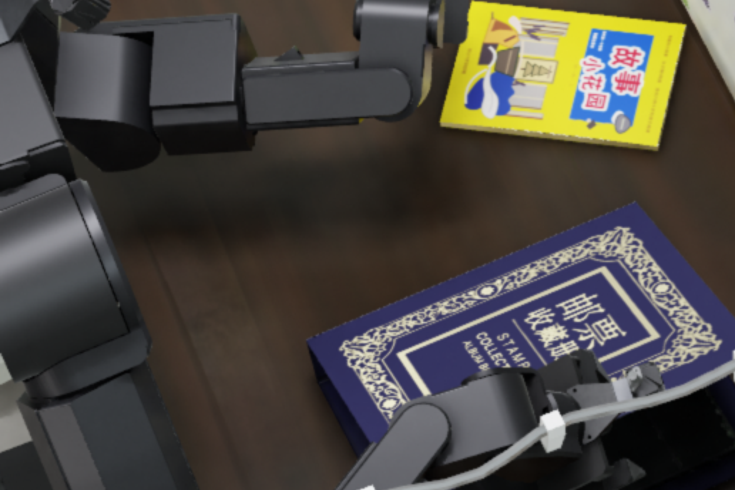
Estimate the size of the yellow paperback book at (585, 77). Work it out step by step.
Actual span ≈ 20.6 cm
Edges: (454, 63), (672, 87)
Span in pixels = sqrt((672 - 454)^2 + (87 - 63)^2) = 219 px
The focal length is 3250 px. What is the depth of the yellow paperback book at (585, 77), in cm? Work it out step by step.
Distance = focal length * actual span / span in pixels = 3250 * 20.6 / 219 = 305.7 cm
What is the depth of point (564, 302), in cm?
280.2
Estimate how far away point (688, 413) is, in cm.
280.6
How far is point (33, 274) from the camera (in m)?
2.307
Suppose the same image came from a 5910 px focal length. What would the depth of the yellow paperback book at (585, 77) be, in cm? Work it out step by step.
Distance = focal length * actual span / span in pixels = 5910 * 20.6 / 219 = 555.9 cm
